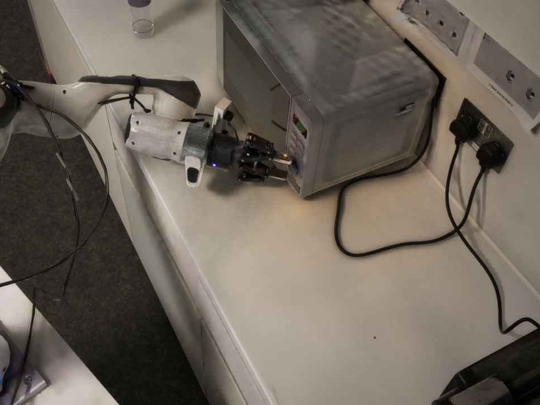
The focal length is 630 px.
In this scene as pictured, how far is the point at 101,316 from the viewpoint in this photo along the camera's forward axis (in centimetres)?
218.4

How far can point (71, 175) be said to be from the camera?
2.562 m

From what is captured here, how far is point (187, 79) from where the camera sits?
1.375 meters

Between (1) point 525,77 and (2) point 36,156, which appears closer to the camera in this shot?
(1) point 525,77

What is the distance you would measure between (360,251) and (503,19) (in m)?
0.685

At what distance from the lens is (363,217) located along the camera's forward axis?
1381 millimetres

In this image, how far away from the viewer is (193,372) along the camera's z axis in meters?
2.080

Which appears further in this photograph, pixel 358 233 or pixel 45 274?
pixel 45 274

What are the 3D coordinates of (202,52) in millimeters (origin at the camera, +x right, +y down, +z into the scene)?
(-182, -402, 1692)

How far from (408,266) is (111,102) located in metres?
0.705

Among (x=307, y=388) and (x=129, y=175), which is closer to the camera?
(x=307, y=388)

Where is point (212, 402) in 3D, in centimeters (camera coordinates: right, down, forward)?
(-16.5, 57.2, 180.8)

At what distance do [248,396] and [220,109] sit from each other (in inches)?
23.52

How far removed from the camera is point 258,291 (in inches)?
49.38

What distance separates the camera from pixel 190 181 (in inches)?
51.68

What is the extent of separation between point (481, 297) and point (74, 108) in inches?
35.47

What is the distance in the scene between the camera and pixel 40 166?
2.583m

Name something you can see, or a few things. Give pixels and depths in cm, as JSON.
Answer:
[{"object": "black power cable", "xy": [418, 158], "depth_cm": 142.6}, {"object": "plastic water bottle", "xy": [139, 11], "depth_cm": 164.5}, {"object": "black plug", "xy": [459, 127], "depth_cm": 127.8}, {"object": "black power cord", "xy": [481, 262], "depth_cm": 130.5}, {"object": "wall socket", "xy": [506, 145], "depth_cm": 121.1}]
